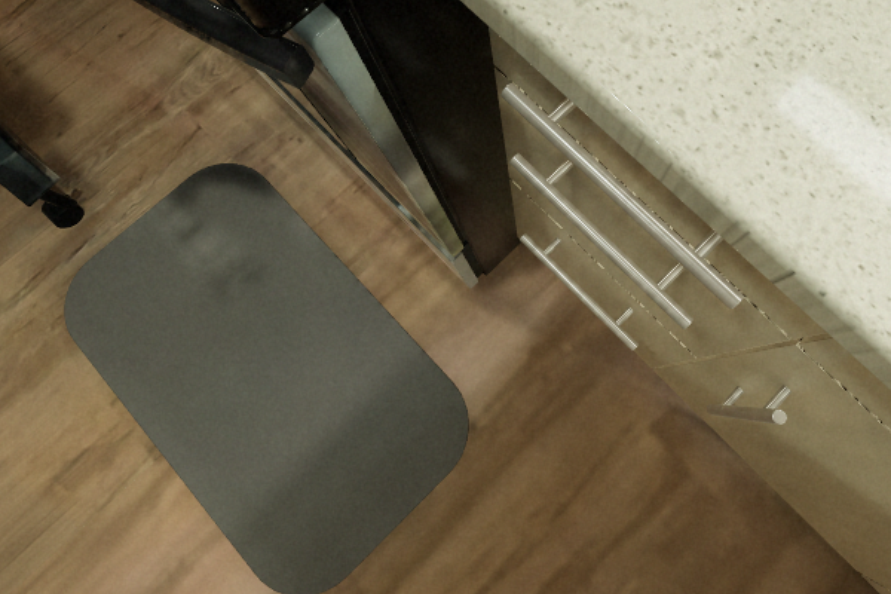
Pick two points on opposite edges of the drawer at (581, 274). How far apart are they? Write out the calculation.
Actual size ≈ 30.7 cm
Edges: (513, 209), (674, 363)
Apparent size = √((674 − 513)² + (363 − 209)²) = 223 px
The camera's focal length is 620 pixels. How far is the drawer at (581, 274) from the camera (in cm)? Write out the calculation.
Distance = focal length × actual size / apparent size = 620 × 30.7 / 223 = 85.4 cm
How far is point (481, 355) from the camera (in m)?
1.14
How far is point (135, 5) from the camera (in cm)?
133.2
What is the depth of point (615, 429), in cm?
110.0
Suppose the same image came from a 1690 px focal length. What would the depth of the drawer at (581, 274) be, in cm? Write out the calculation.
Distance = focal length × actual size / apparent size = 1690 × 30.7 / 223 = 232.7 cm
